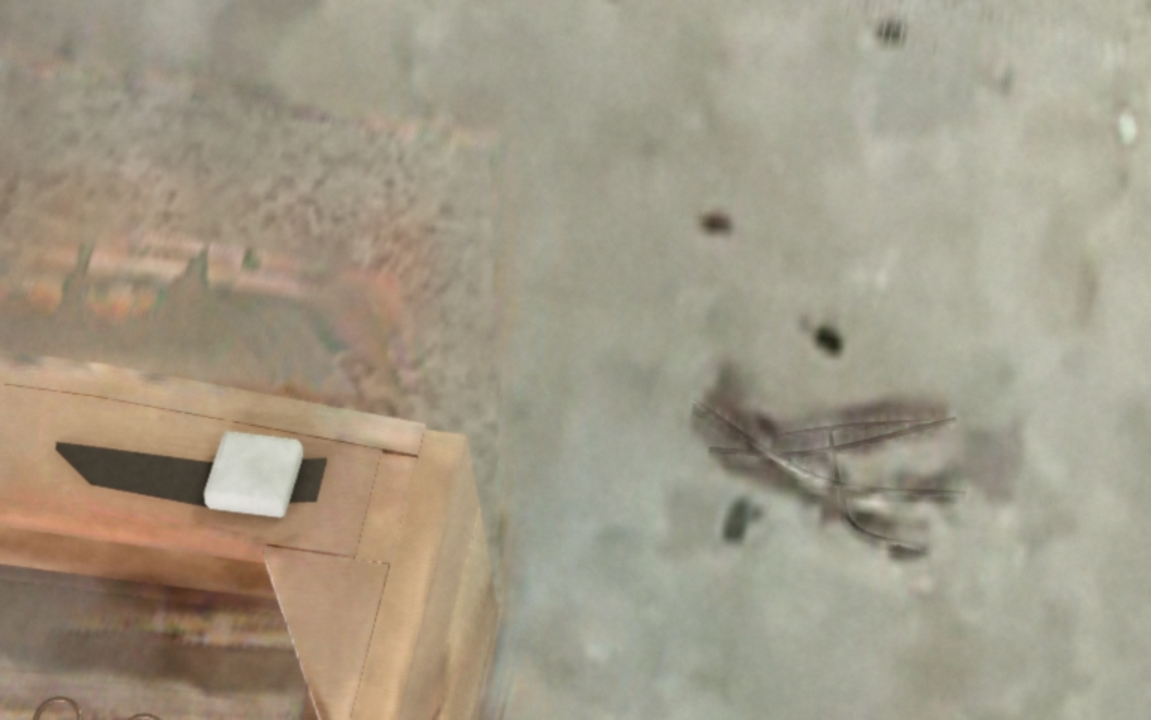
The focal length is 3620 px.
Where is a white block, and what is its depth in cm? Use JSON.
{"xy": [279, 462], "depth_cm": 203.9}
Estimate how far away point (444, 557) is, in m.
2.034
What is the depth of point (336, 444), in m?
2.059
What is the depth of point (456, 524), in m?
2.058
